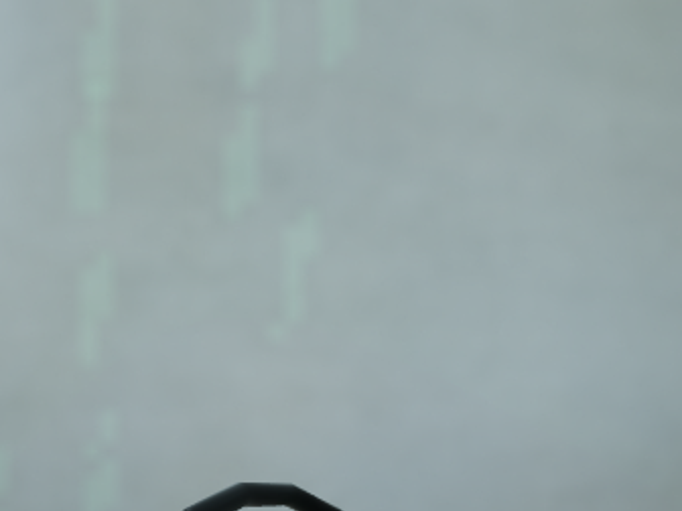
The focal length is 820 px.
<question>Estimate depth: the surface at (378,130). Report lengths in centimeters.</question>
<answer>53.4</answer>
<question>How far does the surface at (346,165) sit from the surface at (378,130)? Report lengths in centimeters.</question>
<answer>3.0</answer>
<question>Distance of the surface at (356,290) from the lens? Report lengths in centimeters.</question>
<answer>54.5</answer>
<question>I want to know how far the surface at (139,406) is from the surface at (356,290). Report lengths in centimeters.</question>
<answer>16.3</answer>
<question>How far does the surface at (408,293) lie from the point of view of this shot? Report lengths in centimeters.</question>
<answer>55.4</answer>
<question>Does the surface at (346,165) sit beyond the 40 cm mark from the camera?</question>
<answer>yes</answer>
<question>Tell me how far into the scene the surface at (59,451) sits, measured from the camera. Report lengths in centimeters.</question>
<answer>51.5</answer>
